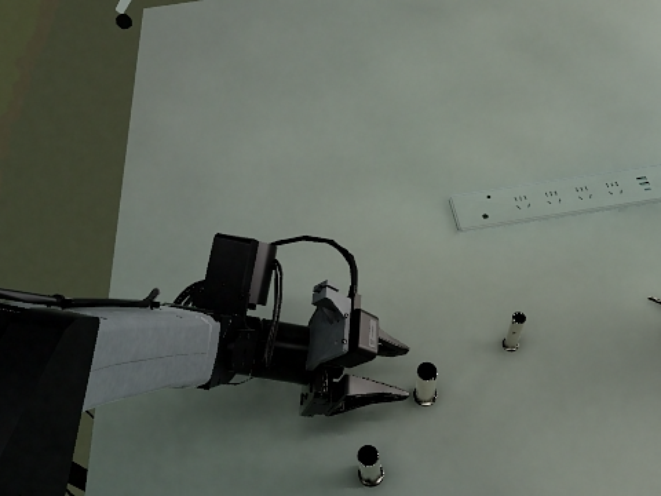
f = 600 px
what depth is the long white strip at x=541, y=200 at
76.8 centimeters
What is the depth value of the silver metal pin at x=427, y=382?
58.5 centimeters
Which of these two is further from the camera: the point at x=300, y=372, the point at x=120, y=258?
the point at x=120, y=258
